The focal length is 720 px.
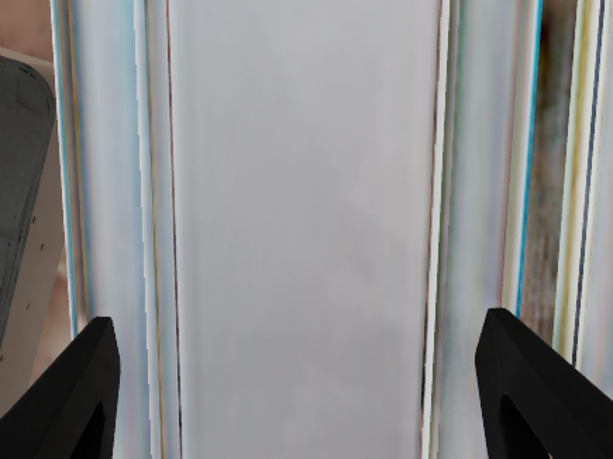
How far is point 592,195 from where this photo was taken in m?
0.114

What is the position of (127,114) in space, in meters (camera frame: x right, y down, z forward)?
(-0.033, -0.021, 0.134)

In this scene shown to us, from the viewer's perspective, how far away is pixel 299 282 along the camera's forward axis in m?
0.115

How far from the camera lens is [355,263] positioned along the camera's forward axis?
11.5 cm

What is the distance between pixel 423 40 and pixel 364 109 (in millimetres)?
13

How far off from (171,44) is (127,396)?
0.073m

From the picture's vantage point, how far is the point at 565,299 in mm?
121

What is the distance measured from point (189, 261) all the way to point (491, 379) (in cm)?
5.6

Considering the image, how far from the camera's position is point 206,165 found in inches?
4.37

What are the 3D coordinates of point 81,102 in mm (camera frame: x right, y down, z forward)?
(-42, -24, 133)

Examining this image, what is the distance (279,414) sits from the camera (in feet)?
0.391

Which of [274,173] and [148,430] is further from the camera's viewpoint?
[148,430]

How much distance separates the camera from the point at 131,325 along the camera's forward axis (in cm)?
14.1

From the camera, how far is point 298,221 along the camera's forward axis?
114 mm

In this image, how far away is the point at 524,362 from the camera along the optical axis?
11.0 centimetres

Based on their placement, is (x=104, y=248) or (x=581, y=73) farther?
(x=104, y=248)

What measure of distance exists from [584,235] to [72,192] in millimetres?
88

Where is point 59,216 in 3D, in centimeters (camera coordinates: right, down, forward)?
(-31.5, -1.7, 91.0)

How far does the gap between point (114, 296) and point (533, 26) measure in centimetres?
9.1

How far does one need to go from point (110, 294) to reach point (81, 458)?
0.034 meters

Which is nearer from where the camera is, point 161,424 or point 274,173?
point 274,173
